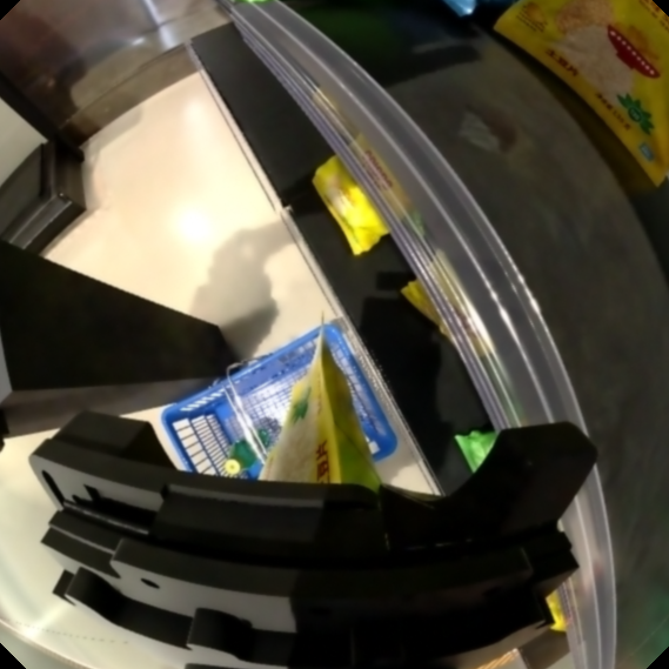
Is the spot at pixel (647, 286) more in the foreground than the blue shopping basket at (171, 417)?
Yes
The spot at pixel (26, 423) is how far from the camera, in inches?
Looks like 7.8 in.
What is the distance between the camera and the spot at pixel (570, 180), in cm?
Approximately 15.2 cm.
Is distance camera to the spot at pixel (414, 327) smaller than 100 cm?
Yes
